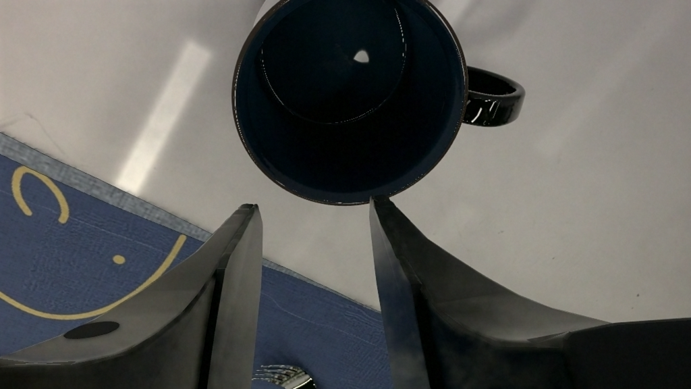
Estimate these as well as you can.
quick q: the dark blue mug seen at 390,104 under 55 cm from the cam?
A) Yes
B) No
A

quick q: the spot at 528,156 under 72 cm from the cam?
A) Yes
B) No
A

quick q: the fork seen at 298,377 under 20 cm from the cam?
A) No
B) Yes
A

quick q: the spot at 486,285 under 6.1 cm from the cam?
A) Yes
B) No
B

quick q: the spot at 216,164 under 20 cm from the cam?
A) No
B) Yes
A

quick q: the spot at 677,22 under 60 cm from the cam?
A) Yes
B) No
A

